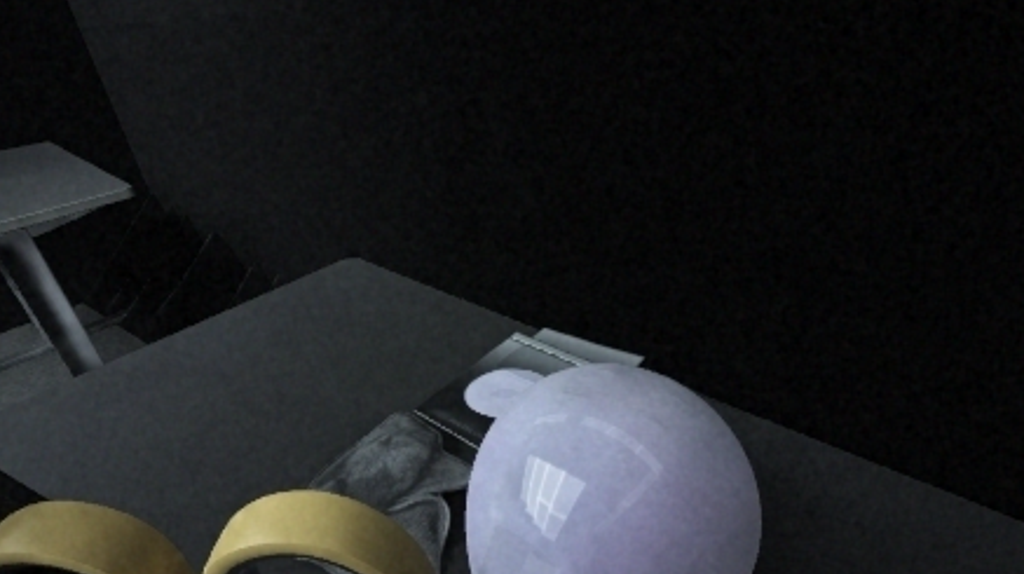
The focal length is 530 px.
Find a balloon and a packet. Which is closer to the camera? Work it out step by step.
Balloon: pixel (589, 458), depth ≈ 26.9 cm
Packet: pixel (549, 336), depth ≈ 62.9 cm
Compare the depths: 26.9 < 62.9
Closer: balloon
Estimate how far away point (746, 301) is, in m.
0.809
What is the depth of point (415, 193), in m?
1.248
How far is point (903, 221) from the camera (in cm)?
63.1
